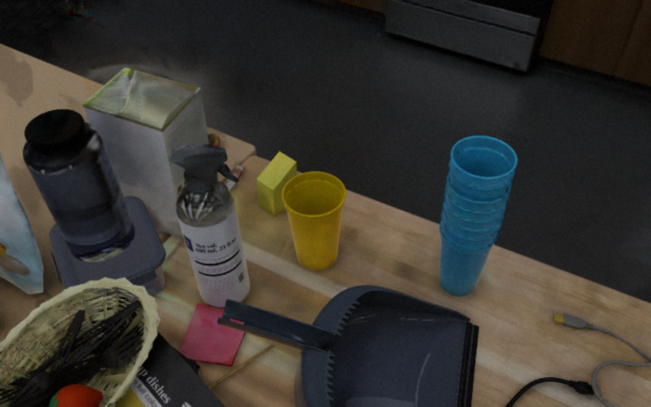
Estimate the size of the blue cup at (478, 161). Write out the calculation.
Real size ≈ 7.5 cm
Edge pixels: (450, 161), (517, 161)
Size in pixels = 517 - 450 = 67 px
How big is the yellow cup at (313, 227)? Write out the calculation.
Real size ≈ 14.4 cm
Edge pixels: (313, 171), (313, 269)
Size in pixels = 269 - 171 = 98 px
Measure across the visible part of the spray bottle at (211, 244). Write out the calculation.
Real size ≈ 6.8 cm
Edge pixels: (187, 249), (241, 239)
Size in pixels = sqrt((241 - 187)^2 + (249 - 239)^2) = 55 px
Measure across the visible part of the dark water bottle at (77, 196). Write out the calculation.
Real size ≈ 8.8 cm
Edge pixels: (48, 207), (118, 181)
Size in pixels = sqrt((118 - 48)^2 + (207 - 181)^2) = 75 px
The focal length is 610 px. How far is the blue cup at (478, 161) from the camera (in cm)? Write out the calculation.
Depth = focal length * real size / size in pixels = 610 * 7.5 / 67 = 68.3 cm
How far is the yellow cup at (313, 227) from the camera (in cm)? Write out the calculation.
Depth = focal length * real size / size in pixels = 610 * 14.4 / 98 = 89.6 cm
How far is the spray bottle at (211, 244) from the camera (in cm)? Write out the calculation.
Depth = focal length * real size / size in pixels = 610 * 6.8 / 55 = 75.4 cm
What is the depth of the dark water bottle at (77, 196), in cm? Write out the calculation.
Depth = focal length * real size / size in pixels = 610 * 8.8 / 75 = 71.6 cm
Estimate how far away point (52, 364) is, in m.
0.703
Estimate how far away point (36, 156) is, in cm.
70.0
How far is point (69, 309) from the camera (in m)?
0.720
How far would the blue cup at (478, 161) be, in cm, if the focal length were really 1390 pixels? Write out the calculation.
Depth = focal length * real size / size in pixels = 1390 * 7.5 / 67 = 155.6 cm
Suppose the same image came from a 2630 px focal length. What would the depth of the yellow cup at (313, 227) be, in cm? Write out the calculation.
Depth = focal length * real size / size in pixels = 2630 * 14.4 / 98 = 386.4 cm
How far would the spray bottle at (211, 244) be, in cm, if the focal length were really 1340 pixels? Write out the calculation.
Depth = focal length * real size / size in pixels = 1340 * 6.8 / 55 = 165.7 cm
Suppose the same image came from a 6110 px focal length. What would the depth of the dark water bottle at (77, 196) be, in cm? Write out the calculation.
Depth = focal length * real size / size in pixels = 6110 * 8.8 / 75 = 716.9 cm
